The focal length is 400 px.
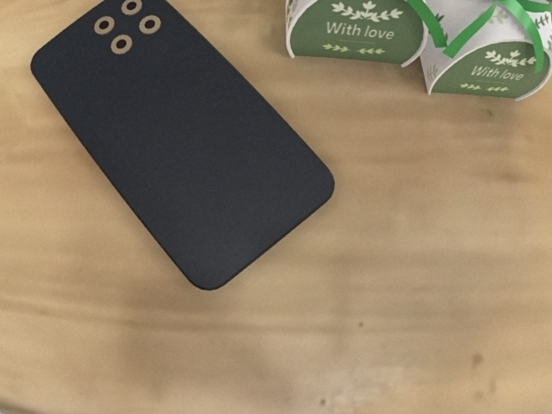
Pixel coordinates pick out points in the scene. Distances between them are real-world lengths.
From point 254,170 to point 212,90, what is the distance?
47 mm

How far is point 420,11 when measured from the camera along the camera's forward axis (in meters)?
0.156

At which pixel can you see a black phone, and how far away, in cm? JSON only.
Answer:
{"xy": [223, 156], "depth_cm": 19.4}

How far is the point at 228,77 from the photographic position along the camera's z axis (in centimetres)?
19.8

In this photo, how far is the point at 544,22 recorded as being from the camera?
0.155 meters

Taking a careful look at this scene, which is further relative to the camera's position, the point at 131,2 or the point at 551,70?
the point at 131,2

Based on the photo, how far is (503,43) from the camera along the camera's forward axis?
16.3 centimetres

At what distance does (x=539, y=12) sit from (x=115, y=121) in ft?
0.732

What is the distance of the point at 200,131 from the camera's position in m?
0.194

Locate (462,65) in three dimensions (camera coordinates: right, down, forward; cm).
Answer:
(9.6, -7.2, 18.2)

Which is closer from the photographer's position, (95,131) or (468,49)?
(468,49)

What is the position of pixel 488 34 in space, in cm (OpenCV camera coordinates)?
(10.2, -8.1, 16.0)

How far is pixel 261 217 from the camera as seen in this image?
191 millimetres

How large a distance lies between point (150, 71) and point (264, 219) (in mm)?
98

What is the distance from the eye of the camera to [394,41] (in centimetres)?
19.2

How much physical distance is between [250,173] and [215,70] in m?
0.058

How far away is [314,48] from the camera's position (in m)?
0.203

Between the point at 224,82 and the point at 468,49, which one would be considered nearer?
the point at 468,49
